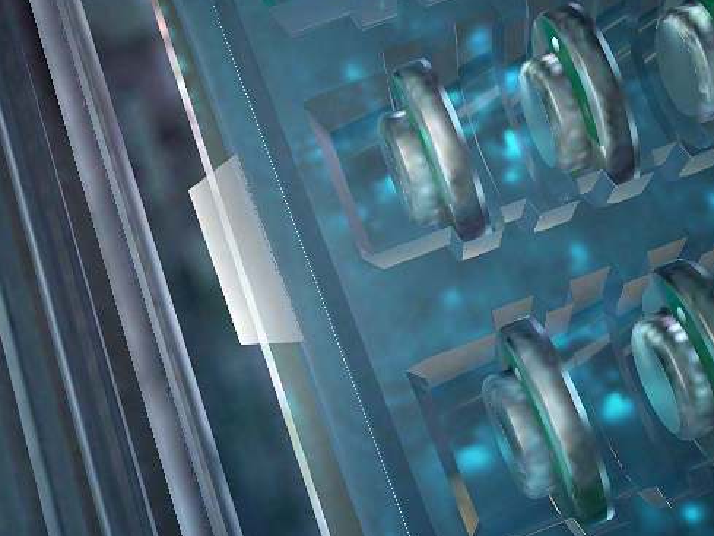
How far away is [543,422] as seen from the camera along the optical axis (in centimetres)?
15.1

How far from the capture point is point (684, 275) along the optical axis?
16.0 centimetres

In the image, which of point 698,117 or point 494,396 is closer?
point 494,396

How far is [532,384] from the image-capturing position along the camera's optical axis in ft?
0.502

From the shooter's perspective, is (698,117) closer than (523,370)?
No

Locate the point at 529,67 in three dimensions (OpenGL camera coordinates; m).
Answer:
(0.028, 0.033, -0.177)

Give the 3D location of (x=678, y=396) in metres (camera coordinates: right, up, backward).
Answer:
(0.047, -0.019, -0.159)

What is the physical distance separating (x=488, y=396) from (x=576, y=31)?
0.190 ft

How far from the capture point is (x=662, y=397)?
6.53 inches

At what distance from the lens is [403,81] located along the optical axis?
0.171 m

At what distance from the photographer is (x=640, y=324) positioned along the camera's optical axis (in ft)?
0.545

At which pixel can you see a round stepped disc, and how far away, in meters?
(592, 100), 0.165 meters

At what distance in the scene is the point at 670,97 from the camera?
19.0cm

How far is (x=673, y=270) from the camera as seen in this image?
162 millimetres

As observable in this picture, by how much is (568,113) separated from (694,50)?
0.023 metres

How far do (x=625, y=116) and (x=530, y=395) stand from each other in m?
0.046
